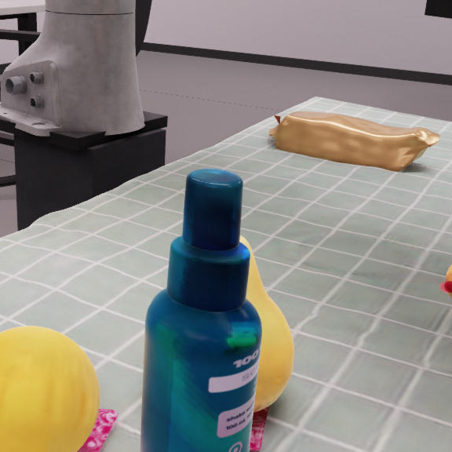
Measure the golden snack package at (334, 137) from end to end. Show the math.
Actual size ≈ 16.6 cm
Edge pixels: (274, 127), (424, 152)
Size in pixels = √((424 − 274)² + (152 − 127)²) = 152 px
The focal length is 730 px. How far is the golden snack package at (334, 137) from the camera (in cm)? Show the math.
Depth = focal length × actual size / size in pixels = 730 × 16.6 / 152 = 79.7 cm
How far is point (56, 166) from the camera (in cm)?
90.4
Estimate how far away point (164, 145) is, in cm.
96.1
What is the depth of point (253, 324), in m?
0.244
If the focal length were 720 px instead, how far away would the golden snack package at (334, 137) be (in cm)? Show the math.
Depth = focal length × actual size / size in pixels = 720 × 16.6 / 152 = 78.6 cm
